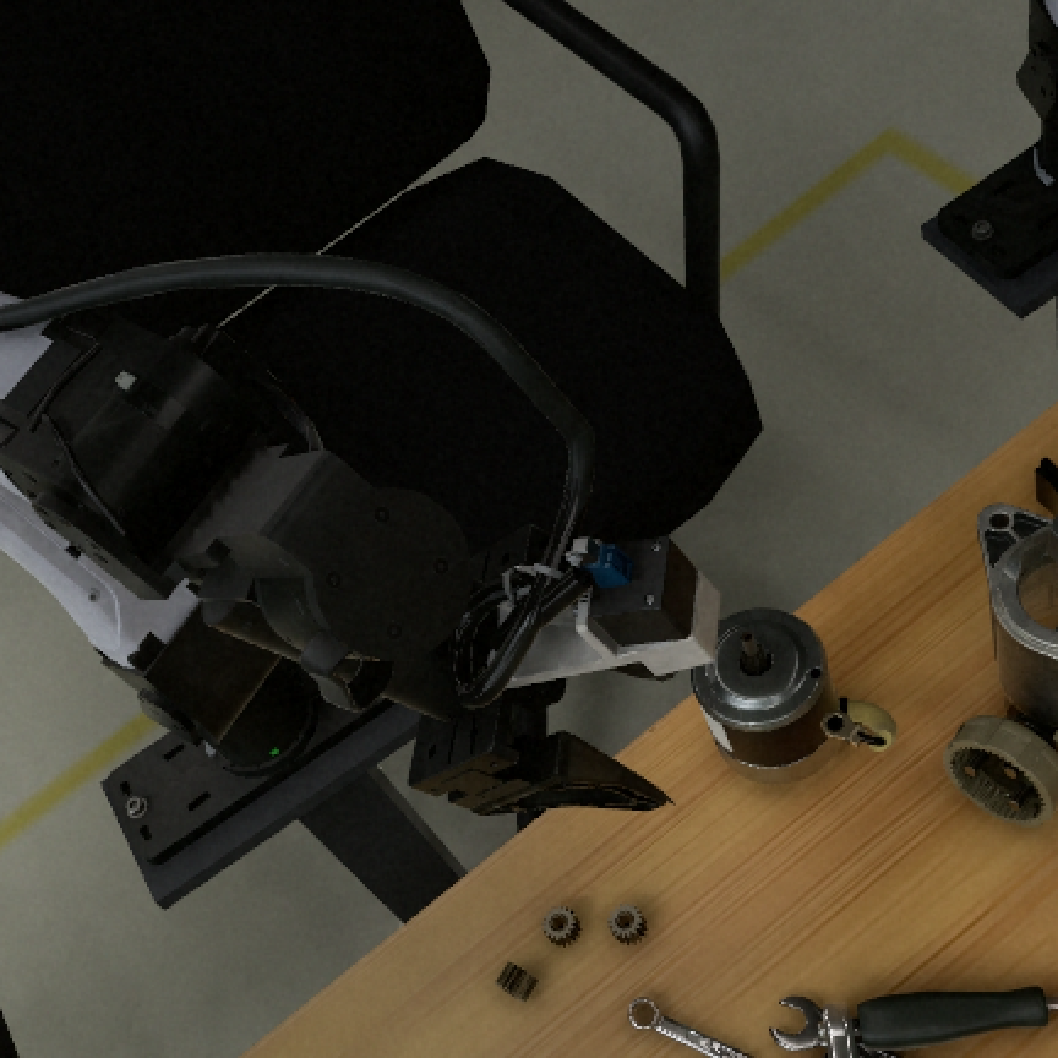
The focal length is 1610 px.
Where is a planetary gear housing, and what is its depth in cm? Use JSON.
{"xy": [1017, 750], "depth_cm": 76.6}
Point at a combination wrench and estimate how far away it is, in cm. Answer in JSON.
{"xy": [696, 1042], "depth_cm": 79.2}
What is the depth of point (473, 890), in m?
0.88
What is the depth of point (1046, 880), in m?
0.79
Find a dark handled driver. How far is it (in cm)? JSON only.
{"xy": [929, 1020], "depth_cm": 74.5}
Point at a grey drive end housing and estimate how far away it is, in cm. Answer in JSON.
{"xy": [1054, 684], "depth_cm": 76.0}
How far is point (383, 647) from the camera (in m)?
0.52
